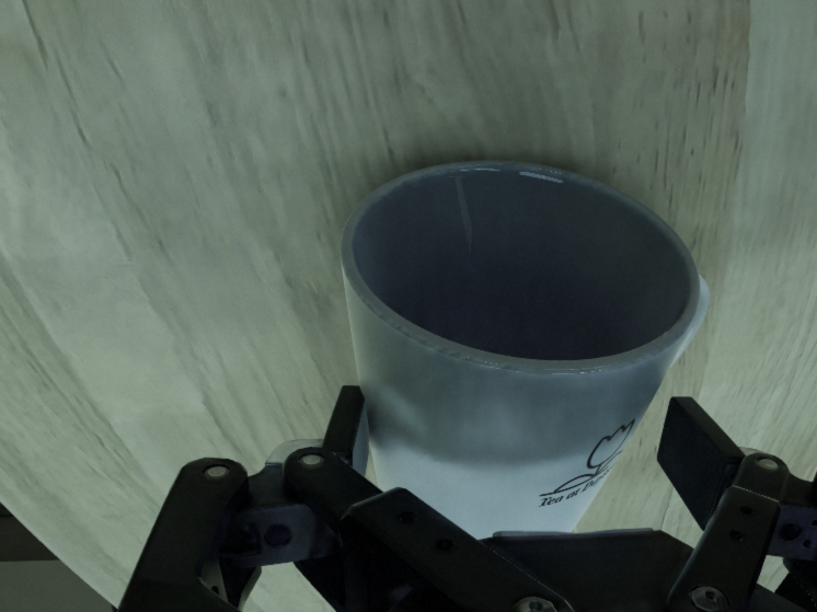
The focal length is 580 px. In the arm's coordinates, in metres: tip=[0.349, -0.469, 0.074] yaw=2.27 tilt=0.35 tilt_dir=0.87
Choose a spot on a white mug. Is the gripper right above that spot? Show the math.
White mug: pixel (542, 303)
Spot straight below the gripper: (499, 330)
Gap right in the image ≈ 0.013 m
Gap up in the image ≈ 0.014 m
Image right, in the arm's axes = (cos(yaw), sin(yaw)) = (cos(2.27), sin(2.27)) = (-0.644, 0.765)
Image up, in the arm's axes = (-sin(yaw), cos(yaw)) = (-0.765, -0.644)
Move = gap right × image right + gap up × image up = 0.013 × (-0.644, 0.765) + 0.014 × (-0.765, -0.644) = (-0.019, 0.001) m
Goal = tip + move = (0.349, -0.469) + (-0.019, 0.001) = (0.330, -0.468) m
Length of the move = √((-0.019)² + 0.001²) = 0.019 m
Lined up (within 0.02 m)? 0.019 < 0.02, so yes
